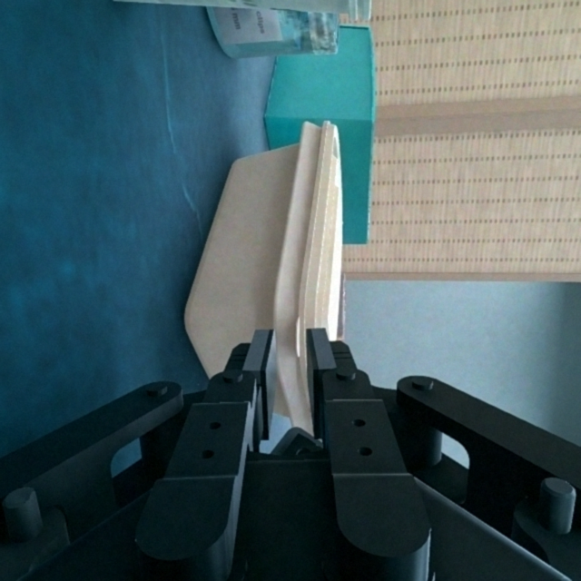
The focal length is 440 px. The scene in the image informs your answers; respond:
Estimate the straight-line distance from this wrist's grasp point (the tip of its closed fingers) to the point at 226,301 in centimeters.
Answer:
6.7

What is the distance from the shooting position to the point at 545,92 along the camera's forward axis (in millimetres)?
1193

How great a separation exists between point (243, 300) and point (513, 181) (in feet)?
4.285

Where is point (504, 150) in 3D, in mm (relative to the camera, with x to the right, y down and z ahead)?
(606, -398, 1259)

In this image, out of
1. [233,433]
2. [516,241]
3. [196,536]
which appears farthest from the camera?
[516,241]

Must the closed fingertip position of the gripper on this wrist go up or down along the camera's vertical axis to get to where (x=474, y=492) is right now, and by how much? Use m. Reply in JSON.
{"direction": "down", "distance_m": 0.017}

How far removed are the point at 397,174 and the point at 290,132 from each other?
1000 millimetres

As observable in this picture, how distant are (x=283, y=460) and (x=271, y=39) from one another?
247 millimetres

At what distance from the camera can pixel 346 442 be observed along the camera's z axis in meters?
0.079

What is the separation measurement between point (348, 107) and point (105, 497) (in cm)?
37.6

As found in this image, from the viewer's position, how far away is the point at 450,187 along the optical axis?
1315 millimetres

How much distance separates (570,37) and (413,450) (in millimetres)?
1420

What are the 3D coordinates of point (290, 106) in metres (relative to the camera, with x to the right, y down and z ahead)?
(0.000, -0.165, 0.399)

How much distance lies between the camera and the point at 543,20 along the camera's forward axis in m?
1.136

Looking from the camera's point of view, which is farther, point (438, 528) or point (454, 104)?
point (454, 104)

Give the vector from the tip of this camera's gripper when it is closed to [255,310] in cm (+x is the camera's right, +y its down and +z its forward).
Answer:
(-1.6, -1.6, 4.8)

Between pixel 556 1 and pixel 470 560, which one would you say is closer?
pixel 470 560

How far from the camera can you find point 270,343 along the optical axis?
0.466 feet

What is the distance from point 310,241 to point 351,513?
6.12 inches

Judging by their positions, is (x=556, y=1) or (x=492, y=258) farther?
(x=492, y=258)

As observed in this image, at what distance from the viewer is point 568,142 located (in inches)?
48.39

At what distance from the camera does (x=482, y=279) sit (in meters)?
1.391

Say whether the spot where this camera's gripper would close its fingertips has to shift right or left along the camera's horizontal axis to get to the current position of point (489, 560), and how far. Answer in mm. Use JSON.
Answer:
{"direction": "right", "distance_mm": 27}

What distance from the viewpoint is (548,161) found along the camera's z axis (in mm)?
1252

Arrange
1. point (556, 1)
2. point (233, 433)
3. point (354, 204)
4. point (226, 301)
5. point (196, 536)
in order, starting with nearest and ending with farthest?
point (196, 536), point (233, 433), point (226, 301), point (354, 204), point (556, 1)

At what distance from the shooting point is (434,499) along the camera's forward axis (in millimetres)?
73

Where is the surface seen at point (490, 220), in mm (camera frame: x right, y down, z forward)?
(600, -211, 1332)
